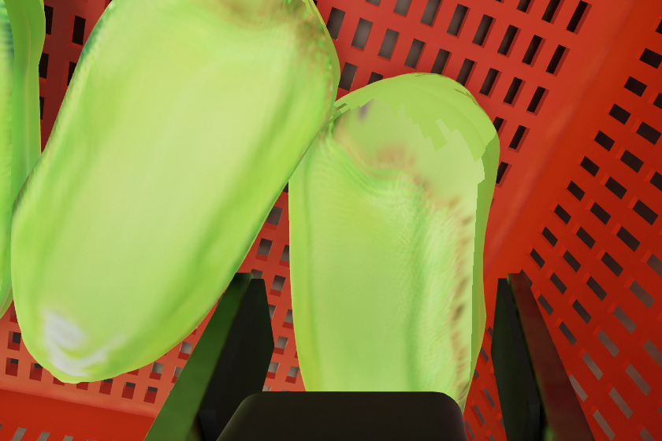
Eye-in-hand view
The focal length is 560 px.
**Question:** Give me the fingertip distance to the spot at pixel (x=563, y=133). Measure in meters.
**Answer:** That's about 0.073 metres.

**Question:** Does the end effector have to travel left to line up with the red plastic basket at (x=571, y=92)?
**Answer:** Nope.

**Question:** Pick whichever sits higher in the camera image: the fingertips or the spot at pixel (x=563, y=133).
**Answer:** In the camera image, the spot at pixel (x=563, y=133) appears higher than the fingertips.

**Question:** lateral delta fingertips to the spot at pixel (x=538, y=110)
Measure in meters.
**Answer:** 0.043 metres right or so.

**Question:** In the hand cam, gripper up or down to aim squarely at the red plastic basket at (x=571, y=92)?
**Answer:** Shift up.

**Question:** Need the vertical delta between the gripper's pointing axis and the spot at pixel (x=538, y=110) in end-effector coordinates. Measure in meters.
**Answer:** 0.039 metres up in the wrist view.

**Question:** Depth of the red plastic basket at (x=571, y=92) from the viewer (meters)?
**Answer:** Depth: 0.154 metres.

